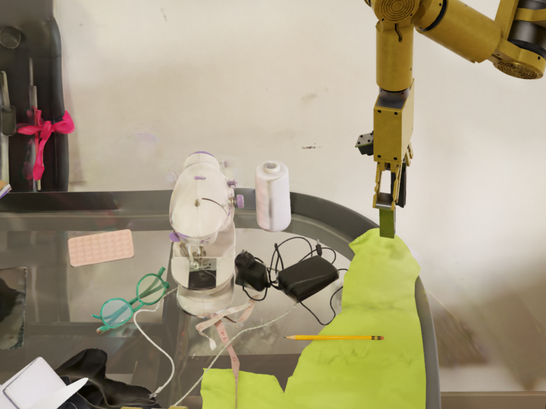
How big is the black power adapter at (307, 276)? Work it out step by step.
Physical span: about 8.8 cm
Edges: (281, 291), (331, 263)
Span in the image = sqrt((331 - 281)^2 + (291 - 263)^2) = 57 px
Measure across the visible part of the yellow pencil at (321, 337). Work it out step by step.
Physical span: about 14.2 cm
Edges: (285, 337), (383, 337)
Span in the image = 383 - 285 = 98 px
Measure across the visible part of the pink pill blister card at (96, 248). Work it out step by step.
Physical span: about 10.1 cm
Edges: (68, 253), (132, 243)
Span in the image = sqrt((132 - 68)^2 + (253 - 243)^2) = 65 px
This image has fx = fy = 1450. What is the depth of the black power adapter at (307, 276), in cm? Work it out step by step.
Depth = focal length * physical span / span in the image = 1450 * 8.8 / 57 = 223.9 cm
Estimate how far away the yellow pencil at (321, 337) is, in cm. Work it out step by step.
Depth = focal length * physical span / span in the image = 1450 * 14.2 / 98 = 210.1 cm
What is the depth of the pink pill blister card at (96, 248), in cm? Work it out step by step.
Depth = focal length * physical span / span in the image = 1450 * 10.1 / 65 = 225.3 cm
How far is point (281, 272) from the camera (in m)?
2.169
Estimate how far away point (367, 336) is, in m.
2.095
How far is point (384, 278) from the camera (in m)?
2.192
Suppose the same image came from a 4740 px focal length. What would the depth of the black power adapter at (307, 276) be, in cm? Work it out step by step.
Depth = focal length * physical span / span in the image = 4740 * 8.8 / 57 = 731.8 cm
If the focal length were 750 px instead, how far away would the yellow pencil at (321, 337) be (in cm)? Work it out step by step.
Depth = focal length * physical span / span in the image = 750 * 14.2 / 98 = 108.7 cm
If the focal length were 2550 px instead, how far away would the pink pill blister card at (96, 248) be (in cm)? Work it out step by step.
Depth = focal length * physical span / span in the image = 2550 * 10.1 / 65 = 396.2 cm
